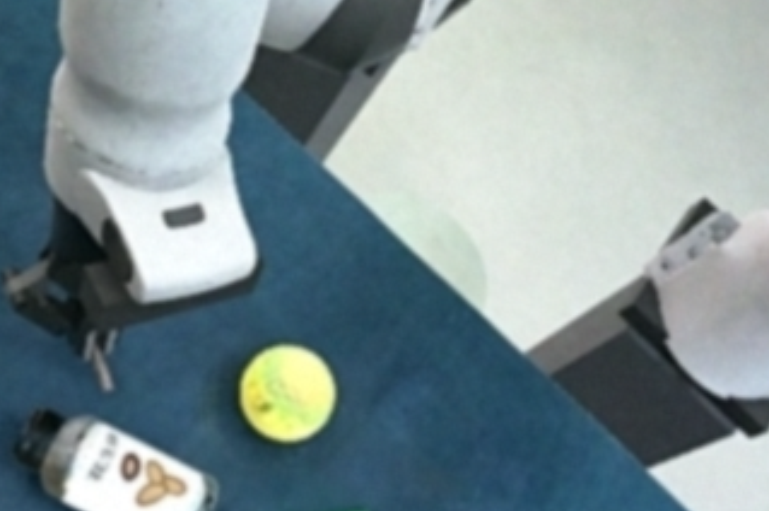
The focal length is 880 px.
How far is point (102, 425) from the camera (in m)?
0.57
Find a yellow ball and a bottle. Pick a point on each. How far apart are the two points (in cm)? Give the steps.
Yellow ball: at (283, 408), depth ≈ 60.9 cm
Bottle: at (169, 502), depth ≈ 55.3 cm
Gap across the image ≈ 8.9 cm
Depth gap = 60.9 − 55.3 = 5.6 cm
Straight-line distance = √(gap across the image² + depth gap²) = √(8.9² + 5.6²) = 10.5 cm
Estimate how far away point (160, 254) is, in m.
0.41
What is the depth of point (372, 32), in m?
0.43
